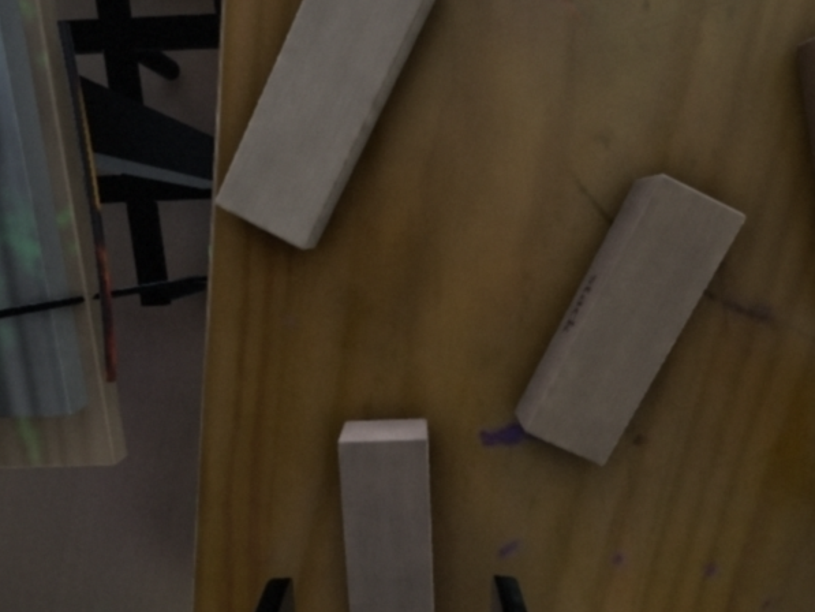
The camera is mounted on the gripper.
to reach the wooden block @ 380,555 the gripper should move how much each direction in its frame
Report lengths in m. 0.005 m to the left, 0.006 m up, 0.009 m forward.
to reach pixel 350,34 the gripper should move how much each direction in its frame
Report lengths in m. 0.010 m to the left, 0.143 m up, 0.008 m forward.
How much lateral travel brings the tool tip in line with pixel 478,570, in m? 0.026 m to the right.
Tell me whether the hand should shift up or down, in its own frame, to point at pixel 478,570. Down.
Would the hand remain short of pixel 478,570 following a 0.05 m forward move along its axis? No.
